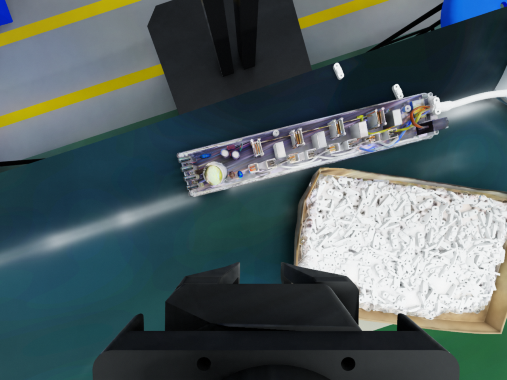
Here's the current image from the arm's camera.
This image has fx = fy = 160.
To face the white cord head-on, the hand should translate 0.23 m right and 0.18 m up.
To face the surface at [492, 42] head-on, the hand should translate 0.32 m right and 0.27 m up.
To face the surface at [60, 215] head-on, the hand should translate 0.28 m left and 0.03 m up.
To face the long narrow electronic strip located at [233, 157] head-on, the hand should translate 0.03 m left and 0.11 m up.
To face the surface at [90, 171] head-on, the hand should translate 0.23 m left and 0.09 m up.
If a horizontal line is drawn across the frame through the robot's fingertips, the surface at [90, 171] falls above it.
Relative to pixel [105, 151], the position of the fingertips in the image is lower.
